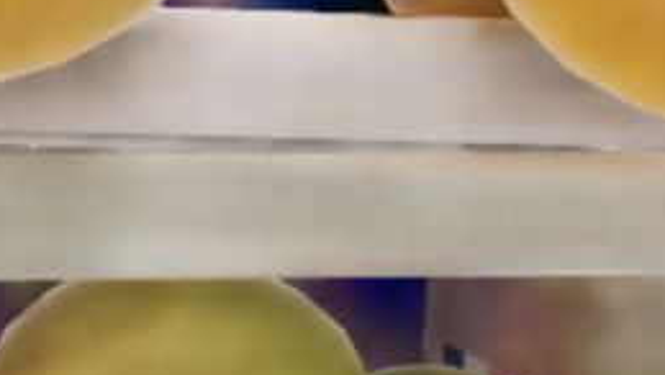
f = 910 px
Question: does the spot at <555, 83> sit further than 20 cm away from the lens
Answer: no

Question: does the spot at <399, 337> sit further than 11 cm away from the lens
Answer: yes

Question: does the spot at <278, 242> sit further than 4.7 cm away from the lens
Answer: yes

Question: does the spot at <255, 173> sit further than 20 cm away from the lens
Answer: no

